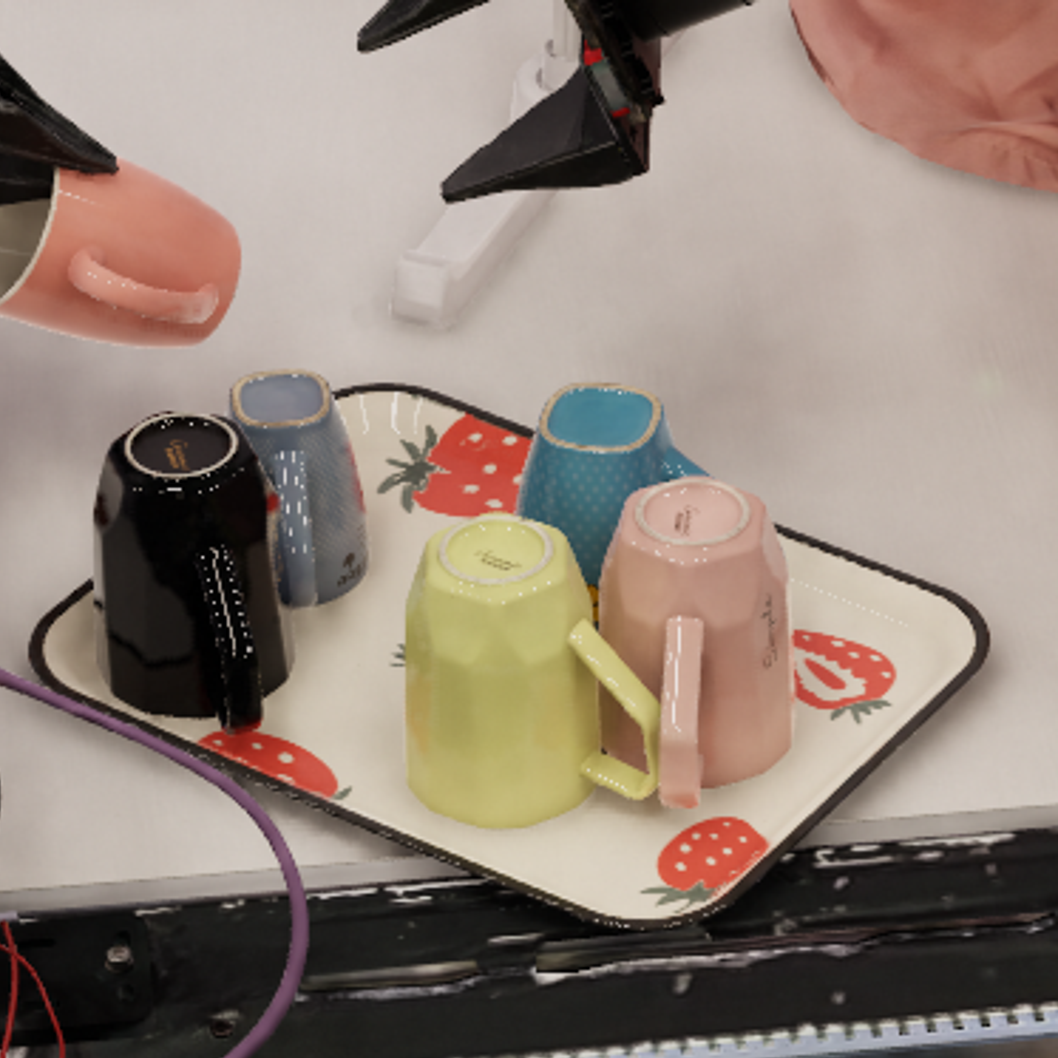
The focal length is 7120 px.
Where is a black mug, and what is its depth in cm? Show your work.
Location: (202, 659)
Opposite edges: (194, 414), (194, 719)
Size in the image = 719 - 414 = 305 px
Real size: about 12.9 cm
Depth = focal length * real size / size in the image = 7120 * 12.9 / 305 = 301.1 cm
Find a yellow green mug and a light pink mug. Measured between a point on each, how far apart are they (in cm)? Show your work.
Yellow green mug: at (509, 574), depth: about 289.9 cm
Light pink mug: at (707, 548), depth: about 290.8 cm
Gap across the image: about 8.2 cm
Depth gap = 290.8 - 289.9 = 0.9 cm
Distance = sqrt(gap across the image^2 + depth gap^2) = sqrt(8.2^2 + 0.9^2) = 8.2 cm
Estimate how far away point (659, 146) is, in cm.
336.5
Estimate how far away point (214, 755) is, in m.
2.960
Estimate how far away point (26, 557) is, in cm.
310.6
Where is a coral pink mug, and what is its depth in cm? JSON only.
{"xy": [151, 273], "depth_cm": 305.9}
